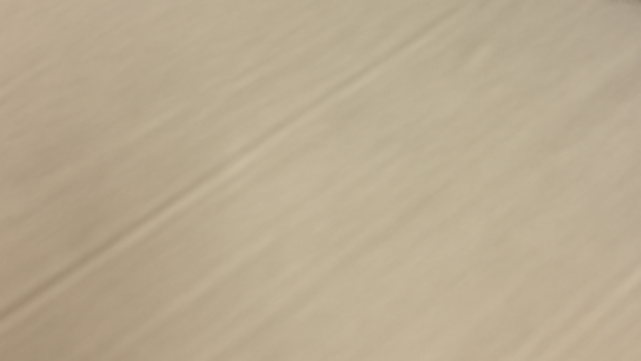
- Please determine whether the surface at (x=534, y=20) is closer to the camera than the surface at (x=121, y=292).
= No
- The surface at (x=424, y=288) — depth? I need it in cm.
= 28.6
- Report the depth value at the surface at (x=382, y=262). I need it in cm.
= 28.9
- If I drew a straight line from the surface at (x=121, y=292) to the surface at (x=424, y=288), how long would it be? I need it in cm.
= 5.8
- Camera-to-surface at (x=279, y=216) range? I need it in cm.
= 29.5
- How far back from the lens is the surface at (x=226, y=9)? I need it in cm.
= 33.1
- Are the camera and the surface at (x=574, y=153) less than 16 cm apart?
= No
